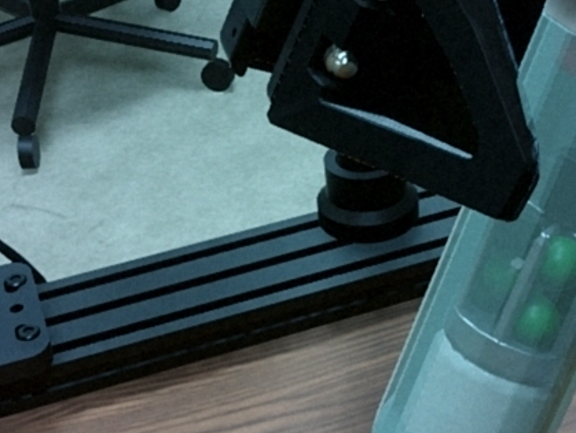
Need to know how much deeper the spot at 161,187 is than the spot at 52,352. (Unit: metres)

The spot at 161,187 sits 1.53 m further back.

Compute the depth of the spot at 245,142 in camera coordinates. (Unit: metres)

2.21 m, roughly.

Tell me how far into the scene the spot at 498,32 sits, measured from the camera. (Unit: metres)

The depth is 0.28 m.

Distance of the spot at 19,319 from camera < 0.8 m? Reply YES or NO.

YES

